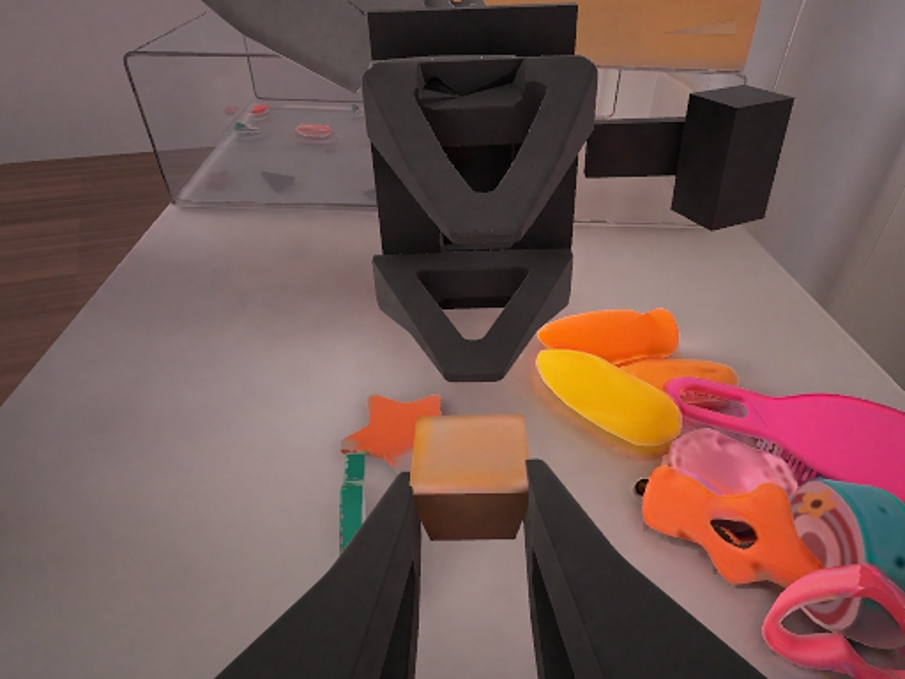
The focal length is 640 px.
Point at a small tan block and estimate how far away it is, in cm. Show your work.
Location: (481, 451)
Edge pixels: (470, 415), (470, 540)
Apparent span = 540 − 415 = 125 px
Real span ≈ 2.2 cm
Depth = focal length × real span / apparent span = 640 × 2.2 / 125 = 11.3 cm
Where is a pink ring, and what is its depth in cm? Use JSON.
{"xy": [824, 649], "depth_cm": 21.9}
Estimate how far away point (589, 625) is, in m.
0.061
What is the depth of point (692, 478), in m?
0.268
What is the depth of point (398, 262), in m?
0.212
